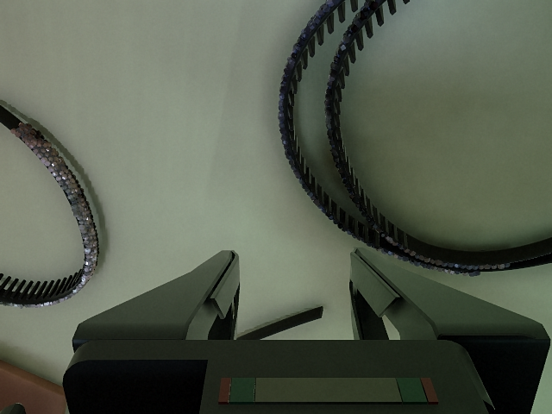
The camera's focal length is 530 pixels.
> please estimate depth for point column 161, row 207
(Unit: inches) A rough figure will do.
That's 10 in.
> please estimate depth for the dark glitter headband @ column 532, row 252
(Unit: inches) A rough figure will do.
That's 9 in.
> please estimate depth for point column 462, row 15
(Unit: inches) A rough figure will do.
That's 7 in.
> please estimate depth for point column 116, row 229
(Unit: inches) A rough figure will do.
That's 11 in.
